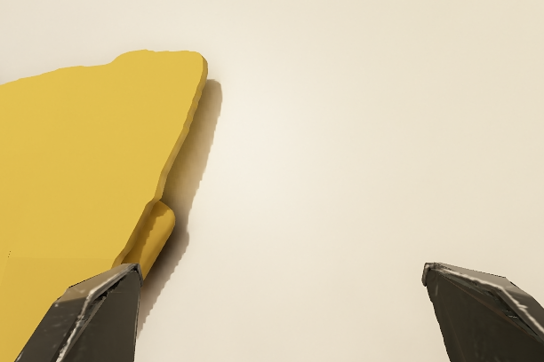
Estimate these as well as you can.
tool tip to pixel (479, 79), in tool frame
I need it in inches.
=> 3.6 to the right, then 1.0 up, then 4.4 forward
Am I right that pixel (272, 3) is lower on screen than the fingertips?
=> No.
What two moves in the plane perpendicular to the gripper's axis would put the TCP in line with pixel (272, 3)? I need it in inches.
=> 0.2 to the right, then 2.1 up
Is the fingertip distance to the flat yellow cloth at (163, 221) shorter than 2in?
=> No.
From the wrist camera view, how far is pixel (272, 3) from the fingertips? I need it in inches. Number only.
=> 7.6
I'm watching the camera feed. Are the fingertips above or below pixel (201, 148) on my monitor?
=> Below.
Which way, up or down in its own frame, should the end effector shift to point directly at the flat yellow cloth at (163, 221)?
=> down
